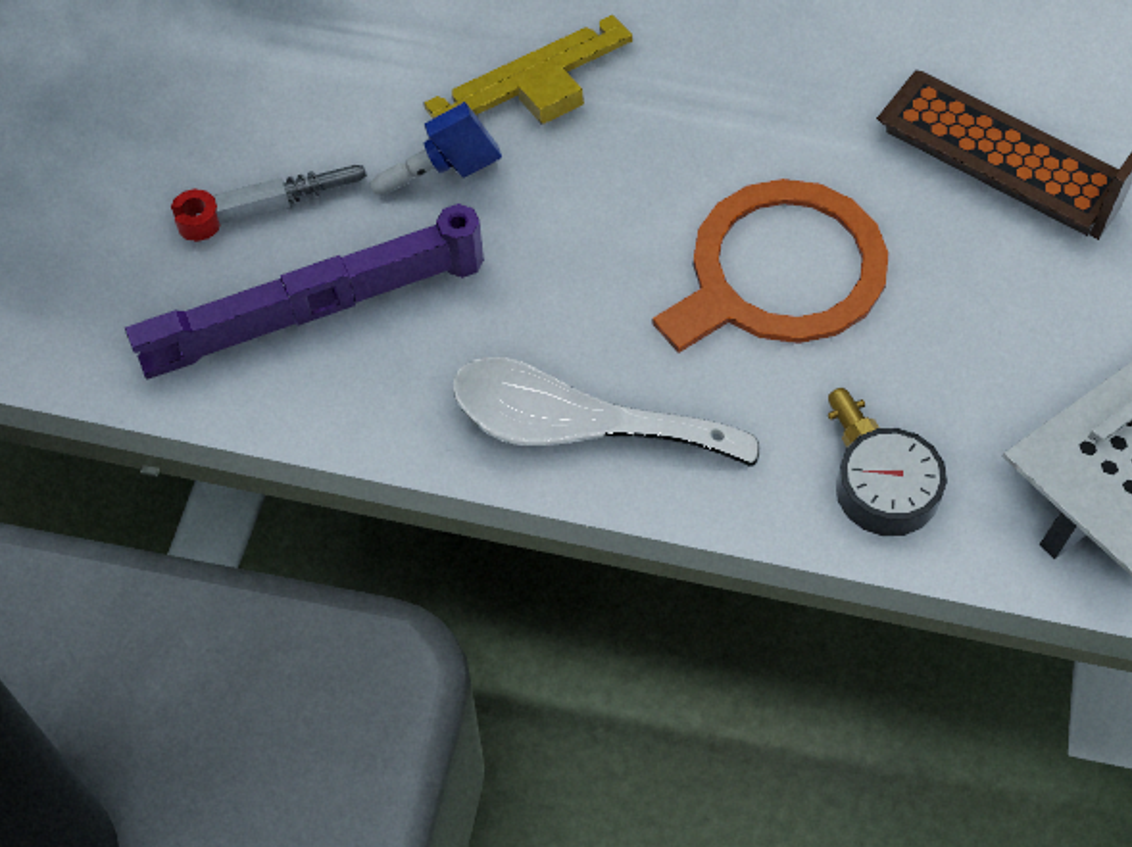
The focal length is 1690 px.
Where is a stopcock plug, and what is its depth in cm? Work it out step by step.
Pixel: (444, 131)
Opposite edges: (371, 190), (485, 128)
Size in the image = √((485 - 371)² + (190 - 128)²) = 130 px
Real size ≈ 6.1 cm
Depth = focal length × real size / size in the image = 1690 × 6.1 / 130 = 79.3 cm
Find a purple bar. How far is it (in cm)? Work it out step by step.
Pixel: (227, 315)
Opposite edges: (133, 349), (480, 234)
Size in the image = √((480 - 133)² + (349 - 234)²) = 366 px
Real size ≈ 16.0 cm
Depth = focal length × real size / size in the image = 1690 × 16.0 / 366 = 73.9 cm
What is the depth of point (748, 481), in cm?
72.5
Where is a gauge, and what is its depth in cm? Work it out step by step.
Pixel: (894, 483)
Opposite edges: (845, 512), (898, 428)
Size in the image = √((898 - 845)² + (512 - 428)²) = 99 px
Real size ≈ 4.3 cm
Depth = focal length × real size / size in the image = 1690 × 4.3 / 99 = 73.4 cm
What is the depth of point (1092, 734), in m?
1.31
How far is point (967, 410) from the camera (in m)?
0.74
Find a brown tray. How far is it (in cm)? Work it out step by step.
Pixel: (1056, 171)
Opposite edges: (903, 86), (1125, 197)
Size in the image = √((1125 - 903)² + (197 - 86)²) = 248 px
Real size ≈ 12.0 cm
Depth = focal length × real size / size in the image = 1690 × 12.0 / 248 = 81.8 cm
